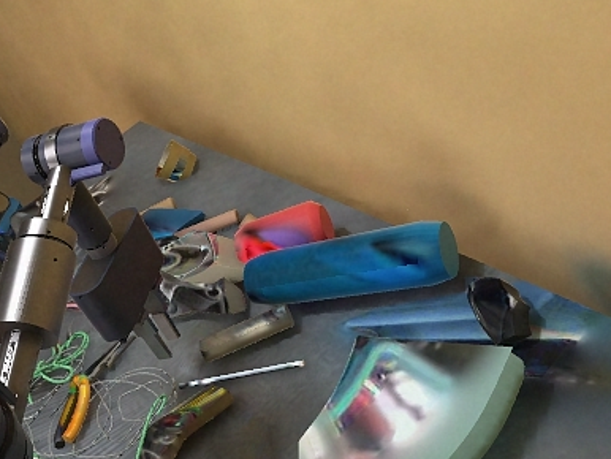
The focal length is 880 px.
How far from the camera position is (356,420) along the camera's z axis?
1.023 metres

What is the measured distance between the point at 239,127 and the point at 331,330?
60.0 cm

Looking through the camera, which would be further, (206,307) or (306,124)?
(306,124)

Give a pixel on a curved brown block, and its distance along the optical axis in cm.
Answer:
[181, 420], 119.2 cm

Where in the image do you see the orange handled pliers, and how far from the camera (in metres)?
[75,402], 1.336 metres

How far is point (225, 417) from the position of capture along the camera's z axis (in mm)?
1200

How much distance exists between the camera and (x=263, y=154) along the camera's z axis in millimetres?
1708

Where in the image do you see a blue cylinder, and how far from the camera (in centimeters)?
[429,254], 114.9 centimeters

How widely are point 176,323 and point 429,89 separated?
1.875ft

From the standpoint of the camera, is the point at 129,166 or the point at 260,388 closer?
the point at 260,388

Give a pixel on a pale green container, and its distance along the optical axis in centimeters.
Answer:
(444,405), 98.6 centimeters

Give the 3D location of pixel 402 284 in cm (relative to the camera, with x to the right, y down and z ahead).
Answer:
(13.1, 7.3, 118.4)

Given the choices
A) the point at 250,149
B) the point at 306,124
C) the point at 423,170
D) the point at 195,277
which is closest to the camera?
the point at 423,170

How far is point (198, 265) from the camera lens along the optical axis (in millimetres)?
1369

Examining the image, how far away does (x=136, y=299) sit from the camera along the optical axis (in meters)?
1.106

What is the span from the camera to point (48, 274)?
0.898 metres

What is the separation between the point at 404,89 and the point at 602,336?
1.286 feet

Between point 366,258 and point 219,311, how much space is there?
26.9cm

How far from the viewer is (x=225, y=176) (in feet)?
5.531

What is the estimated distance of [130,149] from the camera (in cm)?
196.7

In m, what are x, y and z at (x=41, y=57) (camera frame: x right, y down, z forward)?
(-0.778, -0.507, 2.588)
